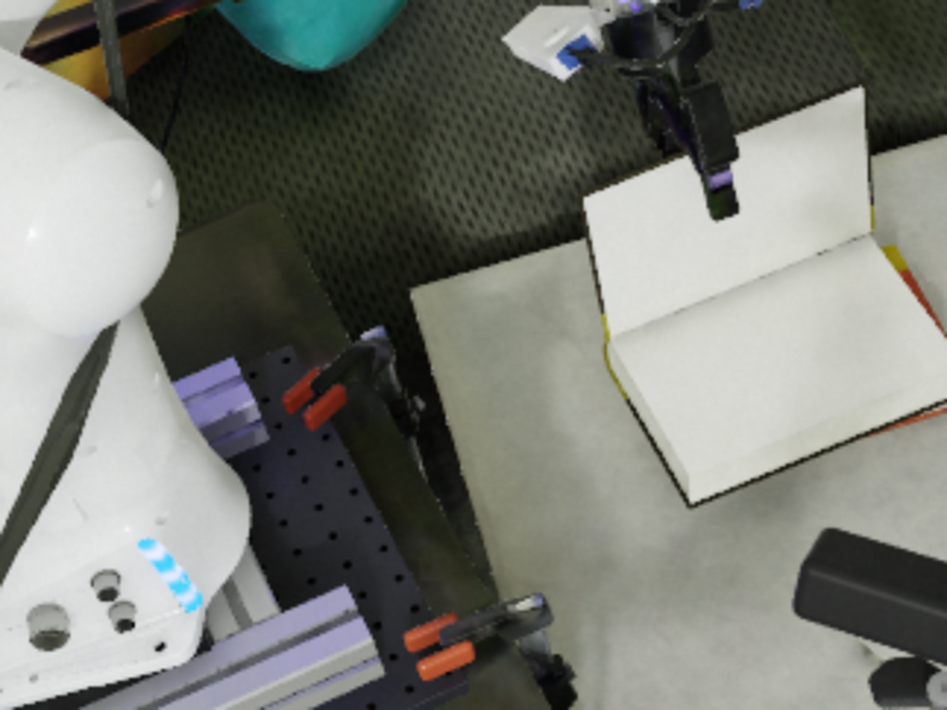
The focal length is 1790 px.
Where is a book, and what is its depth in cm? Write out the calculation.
Position in the image: (757, 397)
Endpoints: (604, 362), (881, 251)
Size in pixels = sqrt((881 - 604)^2 + (362 - 251)^2) = 298 px
Actual size ≈ 24.5 cm
Distance from the camera = focal length * actual size / size in pixels = 1790 * 24.5 / 298 = 147.2 cm
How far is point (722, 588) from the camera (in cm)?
143.6
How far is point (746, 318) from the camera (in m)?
1.471
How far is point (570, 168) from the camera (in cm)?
175.6
